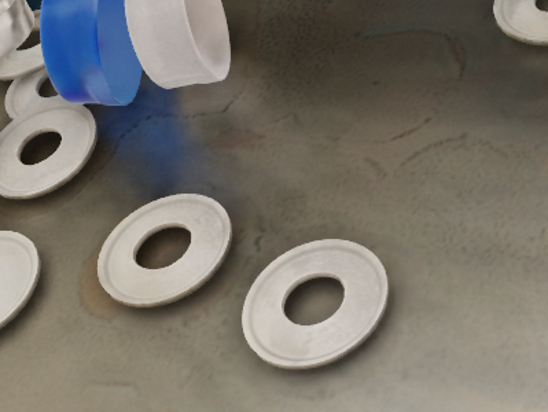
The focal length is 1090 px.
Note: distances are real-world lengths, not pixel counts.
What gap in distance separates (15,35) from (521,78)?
24.8 centimetres

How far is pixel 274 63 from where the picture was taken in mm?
469

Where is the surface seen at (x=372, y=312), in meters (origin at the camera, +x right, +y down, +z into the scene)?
(0.032, 0.035, 0.355)

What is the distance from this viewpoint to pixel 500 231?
1.194 ft

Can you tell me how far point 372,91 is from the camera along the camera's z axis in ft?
1.428

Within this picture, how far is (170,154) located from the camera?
45.1 cm

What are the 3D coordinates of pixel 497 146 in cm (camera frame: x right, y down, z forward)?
(8.1, -2.2, 39.1)

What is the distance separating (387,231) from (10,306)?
0.480ft

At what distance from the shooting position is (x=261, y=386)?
354 millimetres

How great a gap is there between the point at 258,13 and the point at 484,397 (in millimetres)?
239

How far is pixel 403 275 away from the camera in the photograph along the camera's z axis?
0.366 metres

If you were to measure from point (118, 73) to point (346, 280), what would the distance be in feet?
0.587

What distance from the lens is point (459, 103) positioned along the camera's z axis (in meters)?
0.413

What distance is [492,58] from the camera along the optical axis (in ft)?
1.393

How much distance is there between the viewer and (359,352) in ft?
1.149

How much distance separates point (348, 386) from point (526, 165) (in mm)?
104

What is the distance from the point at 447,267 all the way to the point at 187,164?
5.09 inches

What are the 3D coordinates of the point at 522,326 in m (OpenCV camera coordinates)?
(0.078, 0.038, 0.335)
